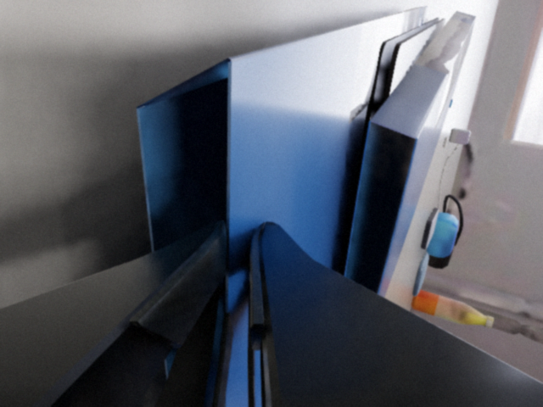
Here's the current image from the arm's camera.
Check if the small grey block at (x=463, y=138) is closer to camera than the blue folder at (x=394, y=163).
no
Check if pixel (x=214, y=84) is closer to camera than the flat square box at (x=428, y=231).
yes
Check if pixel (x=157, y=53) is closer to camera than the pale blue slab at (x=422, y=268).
yes
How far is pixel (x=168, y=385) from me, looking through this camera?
8.0 centimetres
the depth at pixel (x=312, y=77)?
10.6 centimetres
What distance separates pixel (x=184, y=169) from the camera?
9.6 centimetres
